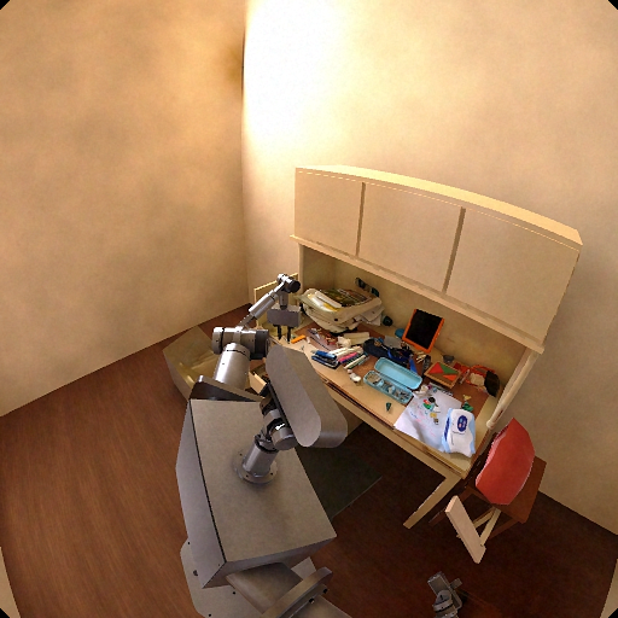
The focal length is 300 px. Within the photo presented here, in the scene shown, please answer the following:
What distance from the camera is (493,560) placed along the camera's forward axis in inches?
38.70

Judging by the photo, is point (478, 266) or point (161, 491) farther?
point (161, 491)

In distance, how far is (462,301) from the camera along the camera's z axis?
922 mm

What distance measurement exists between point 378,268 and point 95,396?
2.307 metres

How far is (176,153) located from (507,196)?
2.236m

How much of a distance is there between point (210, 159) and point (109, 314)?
1.542 metres

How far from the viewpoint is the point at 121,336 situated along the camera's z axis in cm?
222.9

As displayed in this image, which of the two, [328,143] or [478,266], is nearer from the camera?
[478,266]

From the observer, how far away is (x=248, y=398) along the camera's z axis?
22.92 inches

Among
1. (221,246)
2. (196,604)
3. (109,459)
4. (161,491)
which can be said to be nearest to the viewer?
(196,604)

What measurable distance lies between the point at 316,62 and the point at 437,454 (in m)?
2.210

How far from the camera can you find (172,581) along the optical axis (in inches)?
36.34

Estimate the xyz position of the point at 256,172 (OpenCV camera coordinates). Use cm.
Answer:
(-44.1, -115.1, 228.3)

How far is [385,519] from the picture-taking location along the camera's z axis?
1.309 meters

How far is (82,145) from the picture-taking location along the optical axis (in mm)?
1398

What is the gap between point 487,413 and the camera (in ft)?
3.496

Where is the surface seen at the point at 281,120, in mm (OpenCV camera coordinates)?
(-198, -1378, 1853)

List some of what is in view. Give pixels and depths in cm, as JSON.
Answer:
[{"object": "wet wipes pack", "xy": [456, 421], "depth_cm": 96.4}, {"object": "white drawing paper sheet", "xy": [409, 420], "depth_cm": 106.0}, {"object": "orange tablet", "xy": [425, 322], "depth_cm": 141.6}, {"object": "navy pencil case", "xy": [369, 345], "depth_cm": 137.5}]
